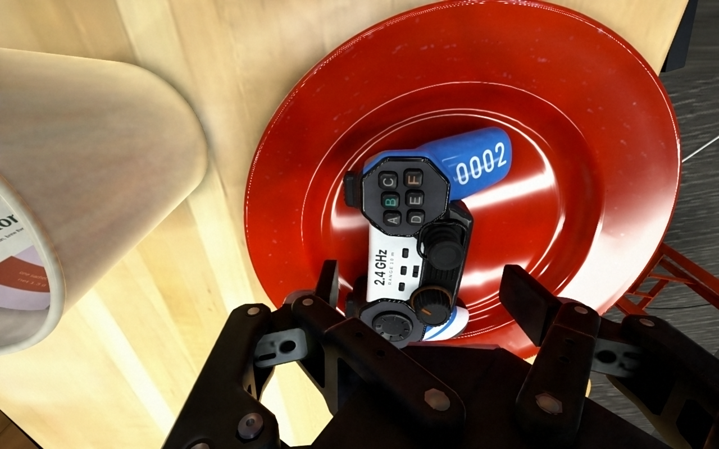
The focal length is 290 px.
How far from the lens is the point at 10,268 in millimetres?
129

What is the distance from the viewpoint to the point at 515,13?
128 mm

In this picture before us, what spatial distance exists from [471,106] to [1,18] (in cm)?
25.3

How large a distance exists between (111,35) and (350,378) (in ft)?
0.680

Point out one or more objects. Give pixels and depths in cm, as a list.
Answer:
- video game controller [406,218]: 15.6 cm

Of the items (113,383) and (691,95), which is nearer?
(113,383)

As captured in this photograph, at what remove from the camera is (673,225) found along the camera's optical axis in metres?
1.290

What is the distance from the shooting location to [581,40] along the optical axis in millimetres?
133

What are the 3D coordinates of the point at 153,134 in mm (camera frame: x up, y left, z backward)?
(40, 92, -131)

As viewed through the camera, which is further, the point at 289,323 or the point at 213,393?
the point at 289,323

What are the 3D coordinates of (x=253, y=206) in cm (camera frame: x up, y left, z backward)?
(1.1, 6.3, -17.5)

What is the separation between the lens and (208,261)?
22.6 cm

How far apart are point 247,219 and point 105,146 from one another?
81mm

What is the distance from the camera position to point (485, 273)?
22.2 centimetres

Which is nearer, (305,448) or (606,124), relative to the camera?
(305,448)

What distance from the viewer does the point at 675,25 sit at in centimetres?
15.0

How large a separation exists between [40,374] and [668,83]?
1721 millimetres

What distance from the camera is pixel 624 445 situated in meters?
0.064
